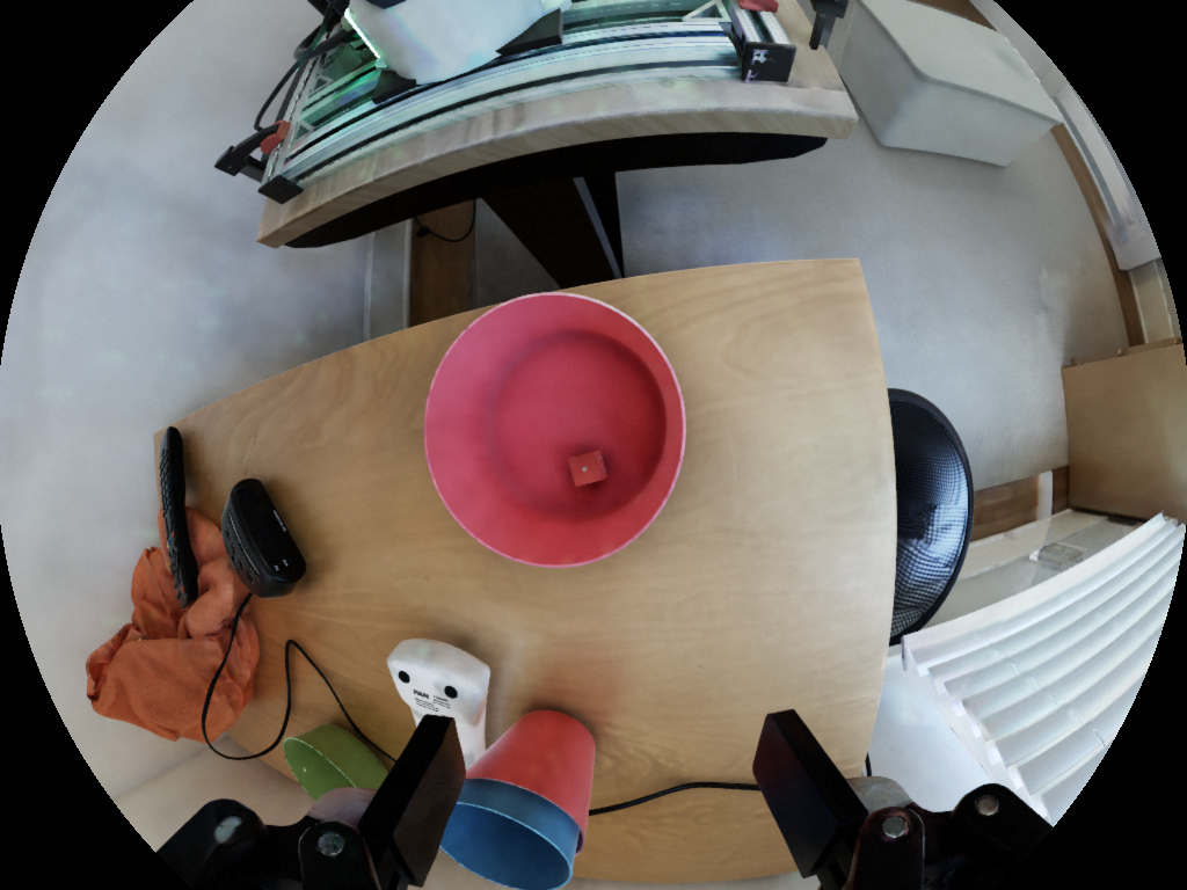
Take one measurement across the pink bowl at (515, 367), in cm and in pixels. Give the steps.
True size ≈ 12.1 cm
Opposite edges: (493, 551), (615, 308)
Apparent size = sqrt((615 - 493)^2 + (551 - 308)^2) = 272 px
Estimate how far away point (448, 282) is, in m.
1.07
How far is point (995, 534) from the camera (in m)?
0.76
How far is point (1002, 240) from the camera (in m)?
0.71
